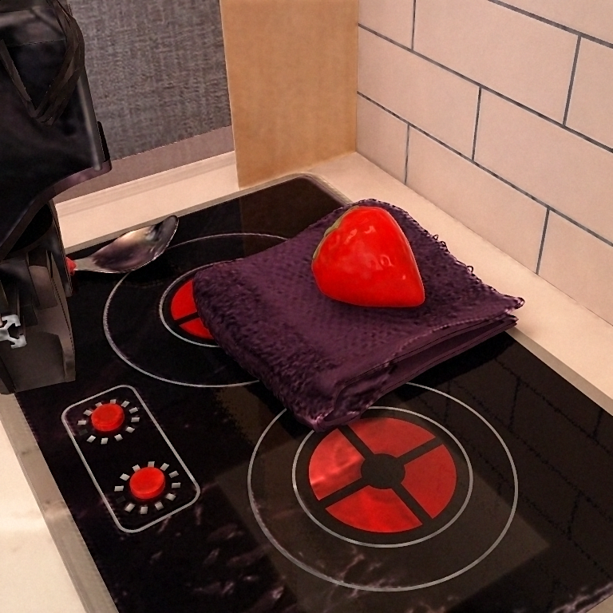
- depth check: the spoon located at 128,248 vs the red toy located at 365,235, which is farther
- The spoon
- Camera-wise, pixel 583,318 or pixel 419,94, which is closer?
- Pixel 583,318
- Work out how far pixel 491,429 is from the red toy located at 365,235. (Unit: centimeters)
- 8.5 centimetres
